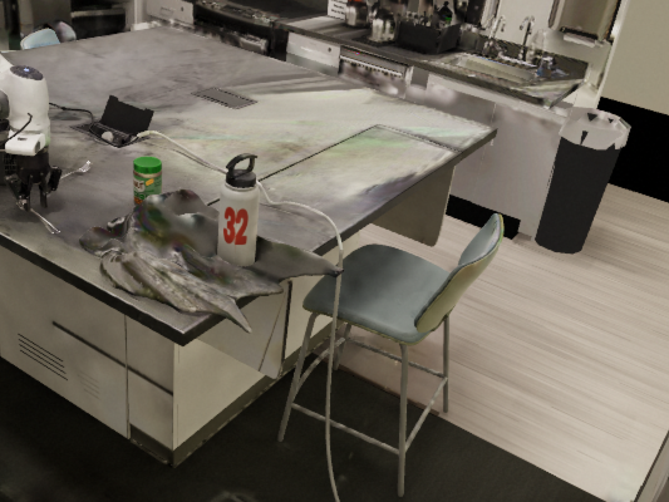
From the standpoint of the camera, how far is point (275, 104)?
2776 millimetres

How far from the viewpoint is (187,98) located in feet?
8.900

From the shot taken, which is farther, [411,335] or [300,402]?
[300,402]

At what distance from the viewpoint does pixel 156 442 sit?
94.05 inches

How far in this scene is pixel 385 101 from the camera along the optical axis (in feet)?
9.804

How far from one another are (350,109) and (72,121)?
41.31 inches

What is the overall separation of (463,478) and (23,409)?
157.8 centimetres

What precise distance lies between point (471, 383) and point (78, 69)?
2.039 meters

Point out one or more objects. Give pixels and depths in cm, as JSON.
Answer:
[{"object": "white water bottle", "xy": [231, 247], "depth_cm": 167.9}, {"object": "grey cloth", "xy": [165, 264], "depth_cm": 162.0}, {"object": "stool", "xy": [422, 294], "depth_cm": 236.2}]

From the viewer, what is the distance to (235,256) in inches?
66.54

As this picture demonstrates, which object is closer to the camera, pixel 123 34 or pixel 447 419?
pixel 447 419

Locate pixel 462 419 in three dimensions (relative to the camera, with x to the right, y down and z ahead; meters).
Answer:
(0.499, 0.657, 2.766)

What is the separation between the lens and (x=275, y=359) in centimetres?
195.6

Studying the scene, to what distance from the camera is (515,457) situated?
8.610ft

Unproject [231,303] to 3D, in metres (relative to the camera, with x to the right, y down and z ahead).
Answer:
(-0.228, 0.116, 1.582)

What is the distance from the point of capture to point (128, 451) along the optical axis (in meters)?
2.435

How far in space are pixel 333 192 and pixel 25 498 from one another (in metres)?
1.345
